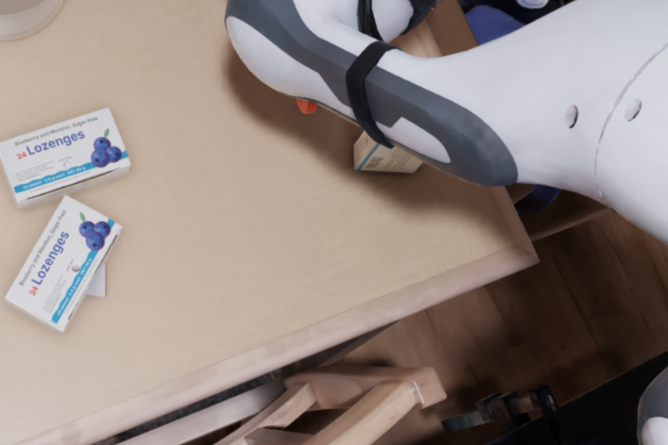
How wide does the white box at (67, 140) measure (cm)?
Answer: 6.9 centimeters
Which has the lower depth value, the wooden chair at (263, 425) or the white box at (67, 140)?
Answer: the white box
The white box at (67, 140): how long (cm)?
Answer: 12.1 centimeters
